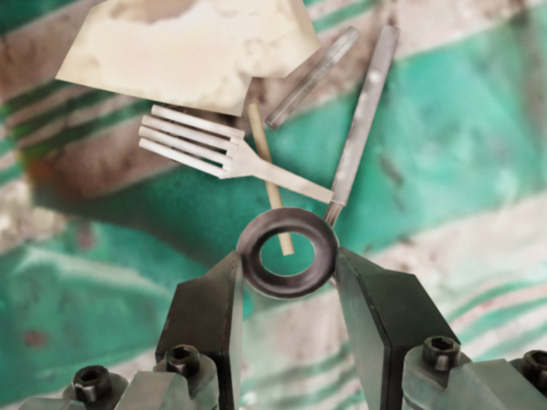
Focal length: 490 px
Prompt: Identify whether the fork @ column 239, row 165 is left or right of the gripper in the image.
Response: left

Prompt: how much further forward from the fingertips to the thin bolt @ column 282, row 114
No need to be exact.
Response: about 11 centimetres

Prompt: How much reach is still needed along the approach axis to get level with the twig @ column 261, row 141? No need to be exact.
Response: about 10 centimetres

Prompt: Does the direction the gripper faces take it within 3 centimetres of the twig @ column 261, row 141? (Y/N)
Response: Y

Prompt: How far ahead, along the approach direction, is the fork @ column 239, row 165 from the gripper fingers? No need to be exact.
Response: about 9 centimetres

